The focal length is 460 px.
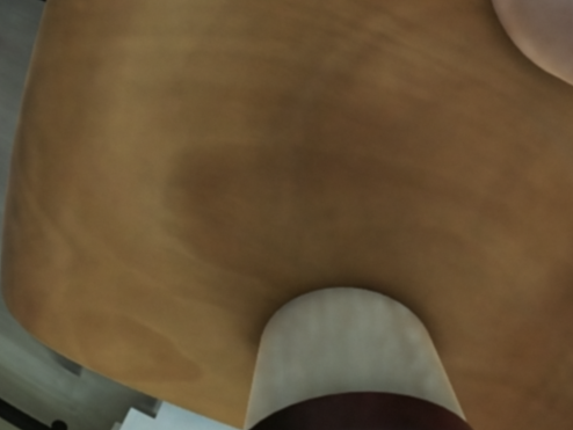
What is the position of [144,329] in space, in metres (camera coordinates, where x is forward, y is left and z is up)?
(0.224, 0.074, -0.058)

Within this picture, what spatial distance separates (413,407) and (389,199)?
9.7 cm

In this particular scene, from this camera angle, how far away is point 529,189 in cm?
18.5

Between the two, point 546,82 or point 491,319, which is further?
point 491,319

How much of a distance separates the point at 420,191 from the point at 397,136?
0.027 m

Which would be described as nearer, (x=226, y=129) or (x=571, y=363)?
(x=226, y=129)

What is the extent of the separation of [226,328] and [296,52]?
131 mm

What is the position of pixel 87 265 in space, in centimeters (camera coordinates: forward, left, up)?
(21.2, 9.8, -2.5)

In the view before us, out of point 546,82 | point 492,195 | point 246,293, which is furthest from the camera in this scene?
point 246,293

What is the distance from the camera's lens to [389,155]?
0.619 feet

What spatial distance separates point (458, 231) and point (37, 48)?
0.220 metres

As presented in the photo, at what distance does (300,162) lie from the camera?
0.618ft

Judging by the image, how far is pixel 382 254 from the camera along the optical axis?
203mm

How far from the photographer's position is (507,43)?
0.159 m

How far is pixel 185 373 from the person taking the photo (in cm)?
23.3

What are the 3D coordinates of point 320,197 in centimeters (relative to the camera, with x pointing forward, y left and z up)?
(19.4, -1.4, 0.7)

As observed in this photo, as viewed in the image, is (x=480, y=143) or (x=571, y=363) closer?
(x=480, y=143)

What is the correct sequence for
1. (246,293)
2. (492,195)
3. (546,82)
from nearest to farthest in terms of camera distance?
(546,82)
(492,195)
(246,293)

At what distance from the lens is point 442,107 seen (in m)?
0.178

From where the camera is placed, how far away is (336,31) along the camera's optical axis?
16.5cm

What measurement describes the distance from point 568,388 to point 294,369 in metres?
0.165

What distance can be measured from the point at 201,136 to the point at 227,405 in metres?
0.148

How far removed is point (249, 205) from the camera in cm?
19.5
